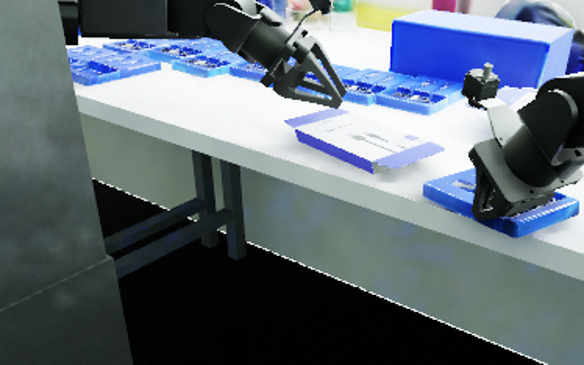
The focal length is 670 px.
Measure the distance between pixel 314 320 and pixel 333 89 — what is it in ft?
3.35

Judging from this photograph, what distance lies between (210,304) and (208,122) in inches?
38.11

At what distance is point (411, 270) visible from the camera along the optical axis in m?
1.75

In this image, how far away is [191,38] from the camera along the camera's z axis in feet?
2.92

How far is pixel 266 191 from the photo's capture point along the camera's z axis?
203.2 centimetres

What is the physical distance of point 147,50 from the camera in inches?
52.63

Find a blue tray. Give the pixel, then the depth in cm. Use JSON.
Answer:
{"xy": [562, 211], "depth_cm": 65.9}

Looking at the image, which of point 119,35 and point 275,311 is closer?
point 119,35

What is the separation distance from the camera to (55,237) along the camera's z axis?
0.38 metres

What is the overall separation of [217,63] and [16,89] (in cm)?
93.4

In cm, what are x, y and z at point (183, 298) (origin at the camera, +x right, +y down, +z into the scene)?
(-29.8, 32.7, 189.4)

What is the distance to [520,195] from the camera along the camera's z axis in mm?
569

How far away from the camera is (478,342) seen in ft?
5.41

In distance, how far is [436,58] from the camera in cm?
113.0

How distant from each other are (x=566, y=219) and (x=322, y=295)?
125.9 centimetres

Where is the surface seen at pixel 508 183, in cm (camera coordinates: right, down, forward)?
(19.2, 0.0, 57.3)
